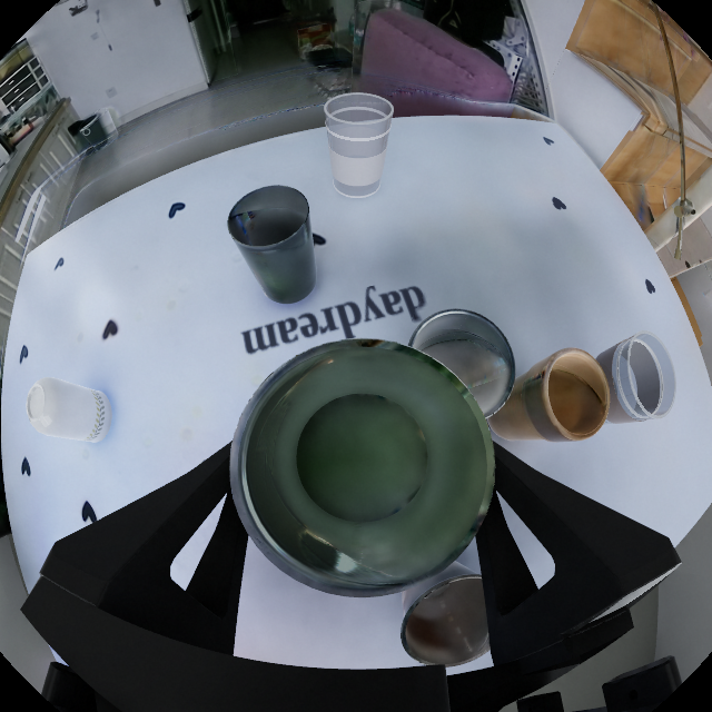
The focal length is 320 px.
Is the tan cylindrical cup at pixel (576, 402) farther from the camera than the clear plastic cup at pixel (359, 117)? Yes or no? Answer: no
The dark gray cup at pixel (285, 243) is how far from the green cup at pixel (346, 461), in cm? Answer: 16.6 cm
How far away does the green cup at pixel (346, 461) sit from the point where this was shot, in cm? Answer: 15.4 cm
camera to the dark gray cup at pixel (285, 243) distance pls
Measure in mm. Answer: 229 mm
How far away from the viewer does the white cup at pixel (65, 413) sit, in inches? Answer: 8.5 in
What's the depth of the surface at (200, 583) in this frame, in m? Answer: 0.072 m
